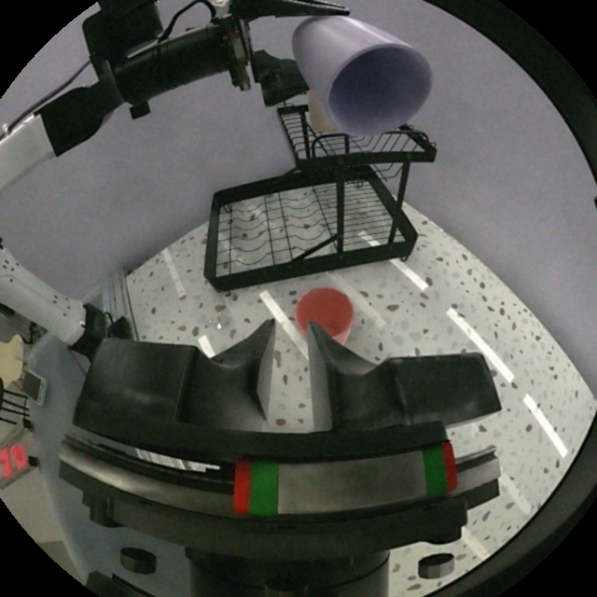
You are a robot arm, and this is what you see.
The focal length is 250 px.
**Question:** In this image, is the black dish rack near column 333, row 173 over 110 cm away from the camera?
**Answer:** nope

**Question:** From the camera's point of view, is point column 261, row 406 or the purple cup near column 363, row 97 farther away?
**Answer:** the purple cup near column 363, row 97

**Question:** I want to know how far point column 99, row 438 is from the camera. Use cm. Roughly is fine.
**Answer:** ~34 cm

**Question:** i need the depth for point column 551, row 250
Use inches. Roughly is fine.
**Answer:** ~11 in

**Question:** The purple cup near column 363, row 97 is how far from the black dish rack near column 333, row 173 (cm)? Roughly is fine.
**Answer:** ~45 cm

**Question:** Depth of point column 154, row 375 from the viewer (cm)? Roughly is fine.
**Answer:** ~3 cm

